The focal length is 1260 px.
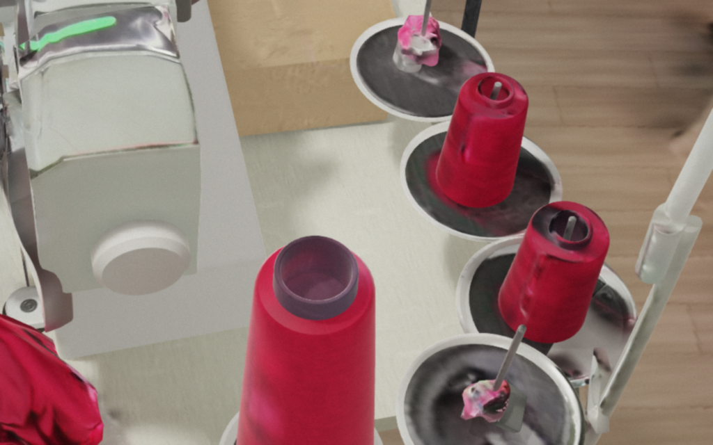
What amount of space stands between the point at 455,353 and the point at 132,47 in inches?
11.74

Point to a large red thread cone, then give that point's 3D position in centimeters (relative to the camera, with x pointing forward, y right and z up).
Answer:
(296,354), at (63.3, -3.0, -6.7)

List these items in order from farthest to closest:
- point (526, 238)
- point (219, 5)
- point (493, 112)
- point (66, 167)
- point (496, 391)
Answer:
point (219, 5) → point (493, 112) → point (526, 238) → point (496, 391) → point (66, 167)

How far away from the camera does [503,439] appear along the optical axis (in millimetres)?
827

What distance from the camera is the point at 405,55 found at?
1.076m

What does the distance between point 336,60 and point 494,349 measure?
1.222ft

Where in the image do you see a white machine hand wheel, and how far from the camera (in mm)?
(149, 250), 803 mm

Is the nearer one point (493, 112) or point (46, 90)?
point (46, 90)

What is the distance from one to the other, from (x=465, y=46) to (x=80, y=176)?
46.5 centimetres

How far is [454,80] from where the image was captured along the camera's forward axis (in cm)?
109.2

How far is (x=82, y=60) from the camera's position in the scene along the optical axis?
31.41 inches

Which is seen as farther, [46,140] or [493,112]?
[493,112]

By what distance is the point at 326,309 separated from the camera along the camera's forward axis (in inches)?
24.30

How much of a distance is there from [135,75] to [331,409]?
0.258 metres

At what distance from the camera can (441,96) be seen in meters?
1.079

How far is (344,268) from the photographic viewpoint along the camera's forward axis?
0.643 metres

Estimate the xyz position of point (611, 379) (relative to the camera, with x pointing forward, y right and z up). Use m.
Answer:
(0.842, 0.171, -0.105)

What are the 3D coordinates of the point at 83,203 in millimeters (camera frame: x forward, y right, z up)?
(780, -169, 12)

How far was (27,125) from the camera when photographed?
775 millimetres
